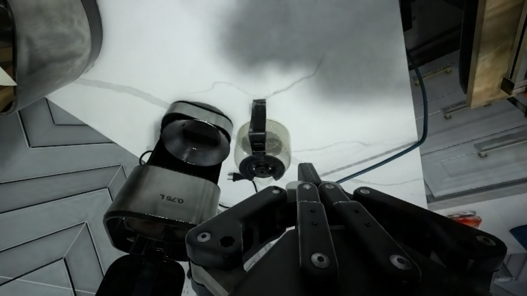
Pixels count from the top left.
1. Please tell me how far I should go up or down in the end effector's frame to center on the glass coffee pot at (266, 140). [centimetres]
Move the gripper 4.2 cm down.
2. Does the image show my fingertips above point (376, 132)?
No.
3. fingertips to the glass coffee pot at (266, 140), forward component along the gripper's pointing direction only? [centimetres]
Looks like 23.1 cm.
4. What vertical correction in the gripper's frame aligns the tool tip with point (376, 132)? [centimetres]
Move 4.5 cm down.
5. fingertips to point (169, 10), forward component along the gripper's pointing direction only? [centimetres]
Looks like 20.8 cm.
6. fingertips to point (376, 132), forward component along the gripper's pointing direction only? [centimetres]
Looks like 31.3 cm.
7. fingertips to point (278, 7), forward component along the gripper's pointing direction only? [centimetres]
Looks like 20.4 cm.
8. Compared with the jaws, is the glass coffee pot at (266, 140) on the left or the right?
Looks like left.
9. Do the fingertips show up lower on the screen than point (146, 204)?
No.
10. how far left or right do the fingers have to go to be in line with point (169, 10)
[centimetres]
Something like 17.7 cm to the left.
